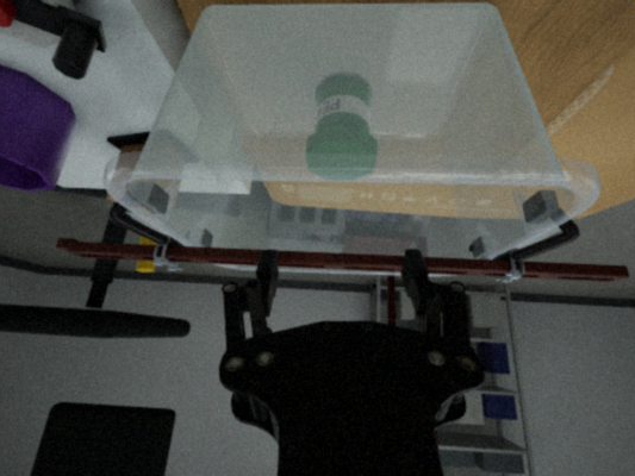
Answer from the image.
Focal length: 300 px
distance camera to pixel (x=530, y=273) ... 0.202 m
camera range to the clear plastic basket at (x=236, y=124) ... 0.162 m
the purple bin at (x=17, y=152) vs pixel (x=145, y=129) nearer ... the purple bin at (x=17, y=152)
pixel (x=549, y=81) distance from viewpoint ... 0.255 m
shallower of pixel (x=441, y=344) and pixel (x=116, y=315) ... pixel (x=441, y=344)
d(pixel (x=441, y=344), the clear plastic basket at (x=236, y=124)) ... 0.144 m
